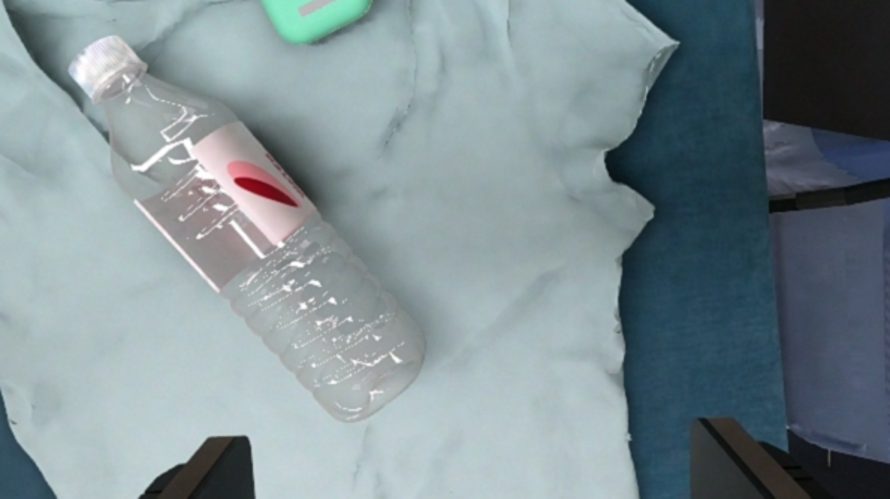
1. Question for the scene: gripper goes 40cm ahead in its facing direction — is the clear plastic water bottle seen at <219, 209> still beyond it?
No.
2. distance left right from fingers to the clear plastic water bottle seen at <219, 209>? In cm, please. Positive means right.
-12
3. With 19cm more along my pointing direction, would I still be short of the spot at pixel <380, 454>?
Yes.
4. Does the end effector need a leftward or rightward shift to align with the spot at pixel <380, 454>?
left
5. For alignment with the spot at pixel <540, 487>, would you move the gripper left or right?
right
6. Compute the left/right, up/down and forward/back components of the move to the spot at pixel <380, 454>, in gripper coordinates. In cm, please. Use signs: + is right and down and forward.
(-5, 13, 28)
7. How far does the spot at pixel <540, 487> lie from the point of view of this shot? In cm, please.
45
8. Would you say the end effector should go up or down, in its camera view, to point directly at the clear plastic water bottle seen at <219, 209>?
up
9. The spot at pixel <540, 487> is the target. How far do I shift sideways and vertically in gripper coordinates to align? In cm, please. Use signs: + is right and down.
(5, 15)
